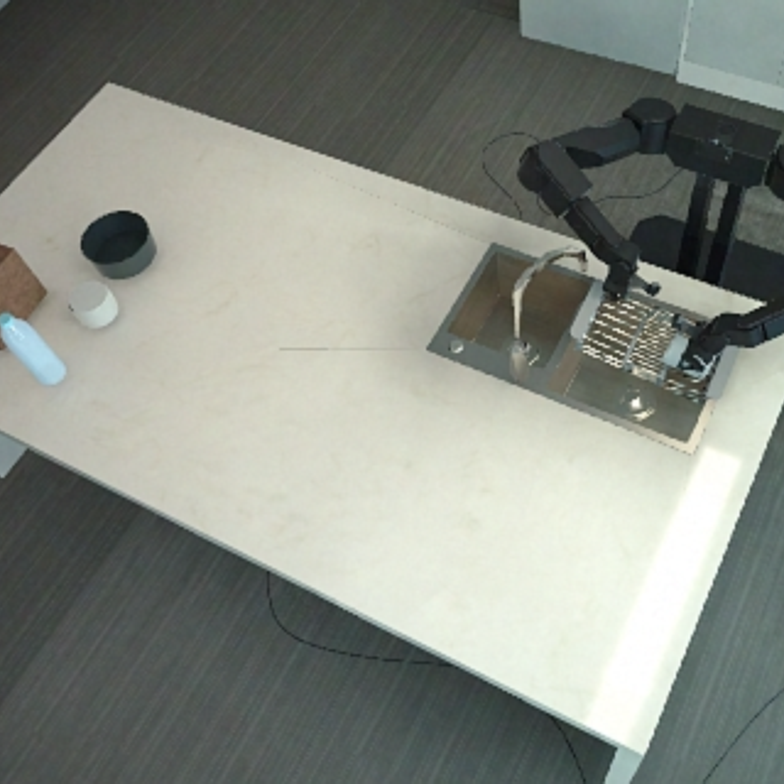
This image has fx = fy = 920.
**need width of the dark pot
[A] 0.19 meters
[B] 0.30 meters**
[A] 0.19 meters

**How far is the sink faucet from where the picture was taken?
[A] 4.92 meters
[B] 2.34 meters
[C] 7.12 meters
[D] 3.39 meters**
[B] 2.34 meters

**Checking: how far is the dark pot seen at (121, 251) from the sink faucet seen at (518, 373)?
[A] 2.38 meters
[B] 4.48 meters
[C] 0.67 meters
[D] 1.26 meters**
[D] 1.26 meters

